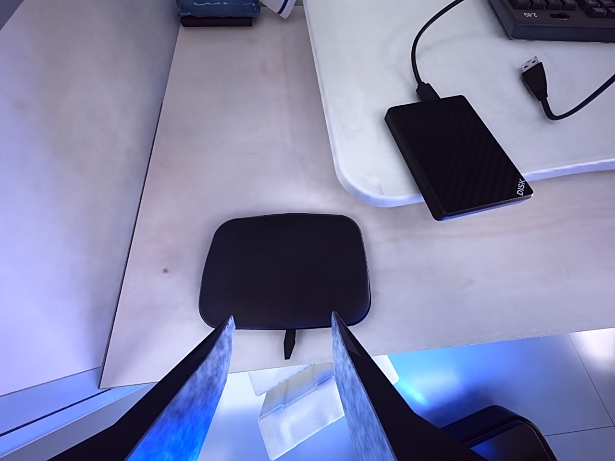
Operator: What's the camera's distance to the spot at pixel [279, 146]? Round it.
Robot: I'd say 0.26 m.
Operator: Is it the spot at pixel [334, 189] or the black portable hard drive at [450, 140] that's closer to the camera?
Robot: The black portable hard drive at [450, 140], by the look of it.
Operator: What's the distance to the black storage case at [317, 259] from the camera position? Round it.
Robot: Depth: 0.17 m.
Operator: i need the depth for the spot at pixel [537, 457]
Round it.
Robot: 0.59 m.
Operator: what depth is the dark flat slab at [199, 20] at
Round it.
Robot: The dark flat slab at [199, 20] sits about 0.35 m away.
Operator: How far is the spot at pixel [457, 109] from where the picture was taken? Round it.
Robot: 0.19 m or so.
Operator: Which of the spot at pixel [484, 386] and the spot at pixel [454, 99] is the camera farther from?
Robot: The spot at pixel [484, 386], I'd say.
Operator: What's the distance from my viewpoint to the spot at pixel [198, 208]? Round it.
Robot: It's 0.23 m away.
